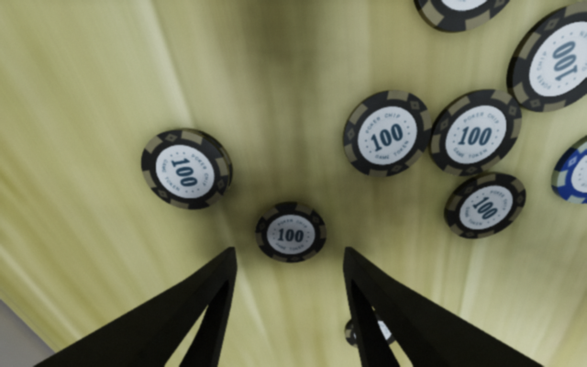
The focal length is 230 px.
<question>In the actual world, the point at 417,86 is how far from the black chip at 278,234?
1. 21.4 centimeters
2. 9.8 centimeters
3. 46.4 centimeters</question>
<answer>2. 9.8 centimeters</answer>
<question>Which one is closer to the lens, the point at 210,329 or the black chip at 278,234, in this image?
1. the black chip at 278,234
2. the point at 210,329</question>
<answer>2. the point at 210,329</answer>
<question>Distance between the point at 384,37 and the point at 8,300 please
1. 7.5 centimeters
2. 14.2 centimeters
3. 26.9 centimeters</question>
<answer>3. 26.9 centimeters</answer>
